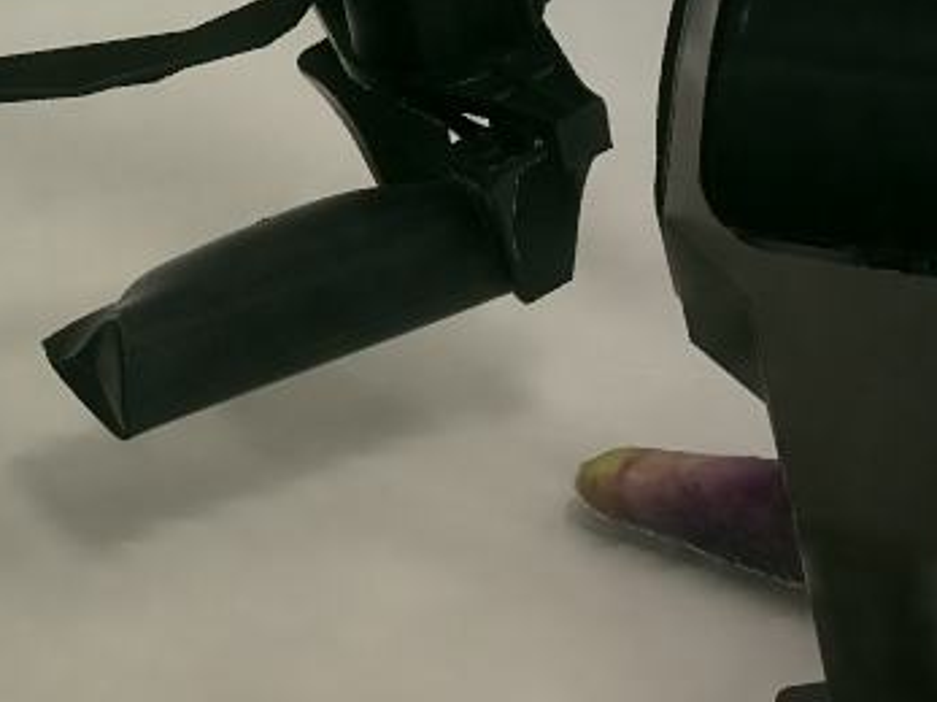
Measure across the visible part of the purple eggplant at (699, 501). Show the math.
Real span: about 3.2 cm
Endpoints: (684, 545), (716, 454)
Span in the image = sqrt((716 - 684)^2 + (545 - 454)^2) = 96 px
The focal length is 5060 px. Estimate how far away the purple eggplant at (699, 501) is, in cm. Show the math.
Distance = focal length * real span / span in the image = 5060 * 3.2 / 96 = 168.7 cm
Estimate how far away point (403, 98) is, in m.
1.674
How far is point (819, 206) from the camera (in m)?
0.964
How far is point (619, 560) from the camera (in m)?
1.698
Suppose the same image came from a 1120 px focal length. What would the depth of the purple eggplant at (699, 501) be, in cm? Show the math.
Distance = focal length * real span / span in the image = 1120 * 3.2 / 96 = 37.3 cm
